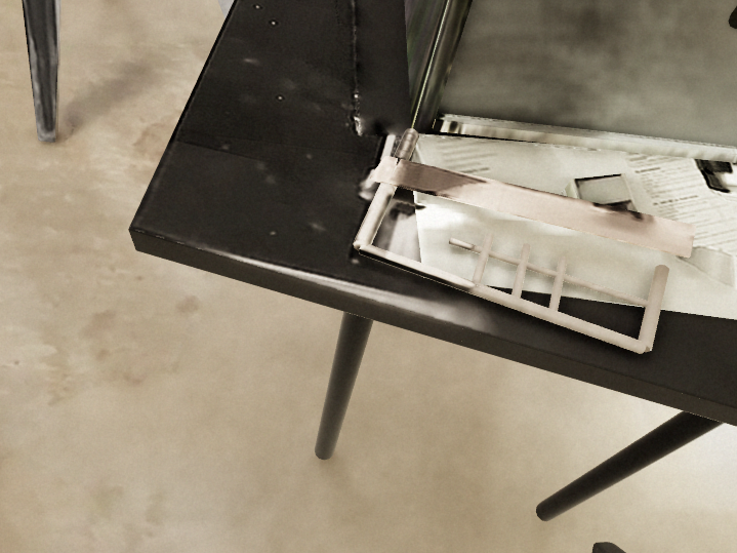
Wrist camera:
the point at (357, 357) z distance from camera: 29.4in
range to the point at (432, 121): 18.3in
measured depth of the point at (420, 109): 17.9in
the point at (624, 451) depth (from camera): 32.0in
